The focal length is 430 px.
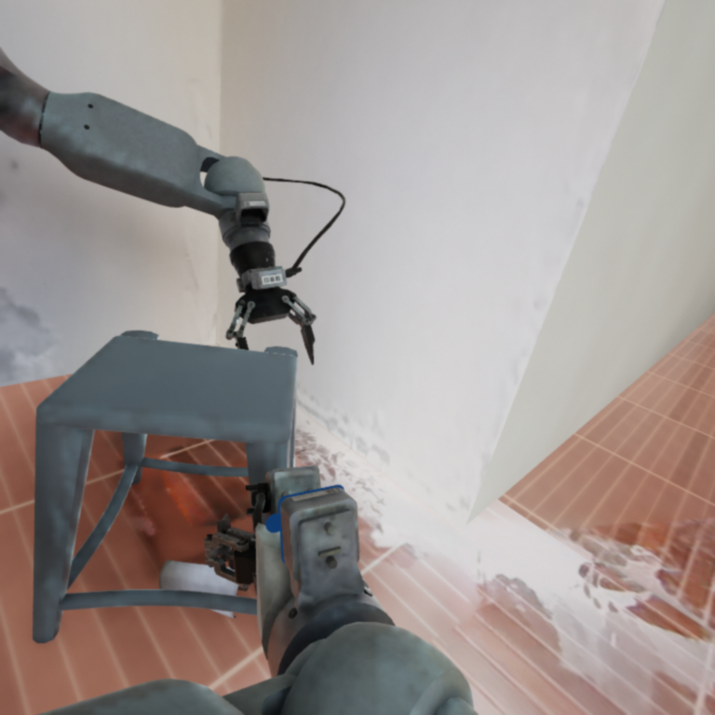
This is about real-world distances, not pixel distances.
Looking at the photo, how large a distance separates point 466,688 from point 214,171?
67.2cm

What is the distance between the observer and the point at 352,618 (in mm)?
244

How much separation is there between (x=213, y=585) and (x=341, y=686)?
1.436 feet

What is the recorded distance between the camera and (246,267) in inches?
24.94

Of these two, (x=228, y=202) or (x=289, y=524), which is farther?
(x=228, y=202)

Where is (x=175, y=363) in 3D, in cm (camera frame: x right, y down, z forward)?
(-21.3, 0.7, 50.5)

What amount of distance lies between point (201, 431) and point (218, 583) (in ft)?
0.839

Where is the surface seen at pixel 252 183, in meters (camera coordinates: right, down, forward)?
(-0.158, -0.263, 0.651)

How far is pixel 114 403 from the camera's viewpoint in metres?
0.415

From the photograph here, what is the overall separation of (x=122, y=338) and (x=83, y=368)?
8.5cm

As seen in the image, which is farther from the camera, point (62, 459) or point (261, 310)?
point (261, 310)

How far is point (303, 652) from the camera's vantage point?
21.9cm

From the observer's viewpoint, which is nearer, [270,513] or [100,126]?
[270,513]

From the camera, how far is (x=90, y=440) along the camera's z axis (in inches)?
17.15

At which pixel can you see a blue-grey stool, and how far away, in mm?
(240,397), 461 mm

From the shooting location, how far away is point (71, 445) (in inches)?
16.28

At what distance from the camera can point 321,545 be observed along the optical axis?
24.4cm

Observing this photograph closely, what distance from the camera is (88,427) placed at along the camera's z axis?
40.6 cm
